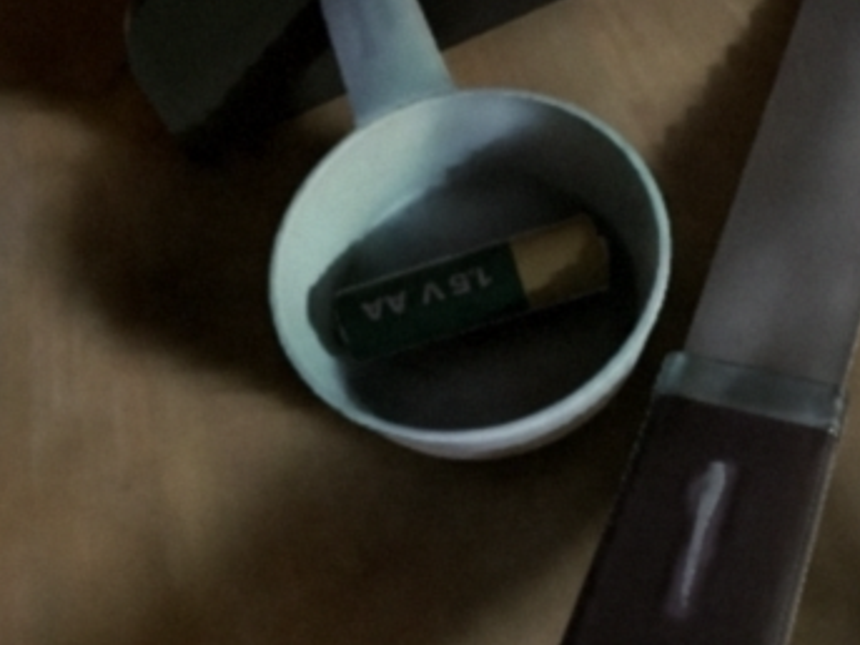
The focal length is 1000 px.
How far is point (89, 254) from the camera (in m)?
0.24
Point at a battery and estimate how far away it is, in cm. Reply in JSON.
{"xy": [445, 282], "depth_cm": 18.0}
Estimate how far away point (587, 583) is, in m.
0.14
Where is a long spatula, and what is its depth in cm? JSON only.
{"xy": [813, 222], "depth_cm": 17.6}
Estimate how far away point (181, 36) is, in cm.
22.0
